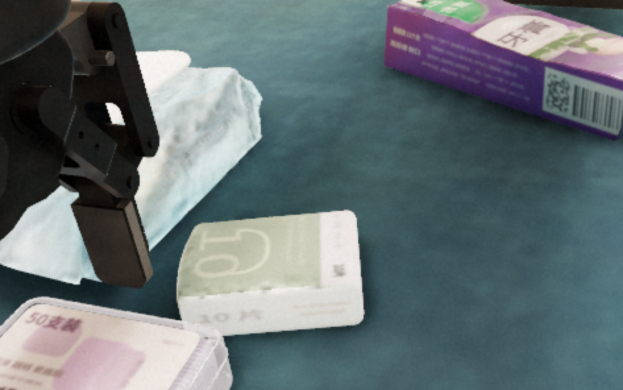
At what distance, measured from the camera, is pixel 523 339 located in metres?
0.278

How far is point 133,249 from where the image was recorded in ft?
0.908

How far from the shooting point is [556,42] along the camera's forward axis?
0.416 meters

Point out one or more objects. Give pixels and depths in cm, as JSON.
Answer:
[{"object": "clear floss pick box", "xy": [49, 368], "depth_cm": 25.7}, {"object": "green small box", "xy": [248, 282], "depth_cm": 28.5}, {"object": "purple toothpaste box", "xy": [598, 88], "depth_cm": 38.0}]

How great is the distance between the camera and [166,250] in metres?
0.351

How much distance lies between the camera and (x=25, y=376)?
0.256m

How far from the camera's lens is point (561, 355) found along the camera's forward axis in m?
0.269

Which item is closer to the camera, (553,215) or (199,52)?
(553,215)

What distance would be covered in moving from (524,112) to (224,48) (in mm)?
238

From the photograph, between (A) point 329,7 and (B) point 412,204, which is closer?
(B) point 412,204

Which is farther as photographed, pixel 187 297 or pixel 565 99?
pixel 565 99

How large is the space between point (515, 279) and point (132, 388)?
0.527 ft

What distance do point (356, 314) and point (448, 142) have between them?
153 millimetres

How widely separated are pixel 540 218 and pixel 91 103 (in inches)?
8.06

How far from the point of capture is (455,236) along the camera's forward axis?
0.336m

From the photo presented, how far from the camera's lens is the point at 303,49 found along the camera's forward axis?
1.774 ft

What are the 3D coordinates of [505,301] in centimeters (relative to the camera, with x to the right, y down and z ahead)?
(7.9, 4.3, 29.7)

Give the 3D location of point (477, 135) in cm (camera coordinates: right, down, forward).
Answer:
(9.4, -3.4, 41.2)
